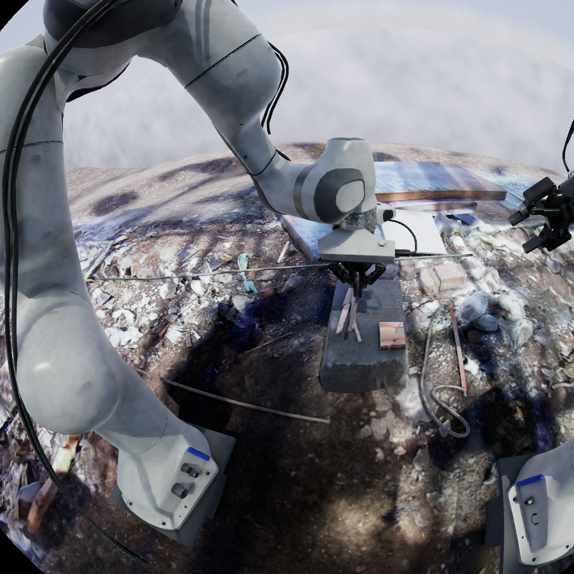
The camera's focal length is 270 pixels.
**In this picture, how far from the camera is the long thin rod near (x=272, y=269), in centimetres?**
92.5

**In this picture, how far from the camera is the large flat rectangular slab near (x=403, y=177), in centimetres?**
127.1

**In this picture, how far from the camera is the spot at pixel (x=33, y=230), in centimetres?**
14.9

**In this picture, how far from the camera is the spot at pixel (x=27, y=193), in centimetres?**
13.4

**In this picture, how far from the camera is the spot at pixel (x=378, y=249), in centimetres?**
43.4

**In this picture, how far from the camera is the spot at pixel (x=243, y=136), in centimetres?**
34.6

